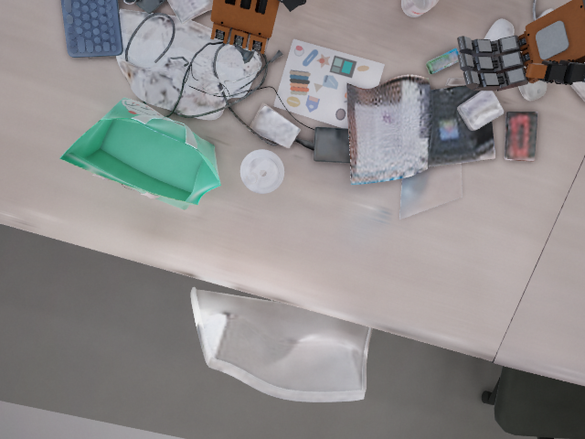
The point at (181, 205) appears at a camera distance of 118 centimeters.
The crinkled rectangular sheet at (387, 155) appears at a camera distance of 136 centimeters.
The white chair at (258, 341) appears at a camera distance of 142 centimeters.
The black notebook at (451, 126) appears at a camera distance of 138 centimeters.
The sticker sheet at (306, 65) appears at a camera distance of 134 centimeters.
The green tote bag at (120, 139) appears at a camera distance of 133 centimeters.
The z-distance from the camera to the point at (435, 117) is 138 centimeters.
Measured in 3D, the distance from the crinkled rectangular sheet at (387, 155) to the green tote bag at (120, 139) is 62 centimeters.
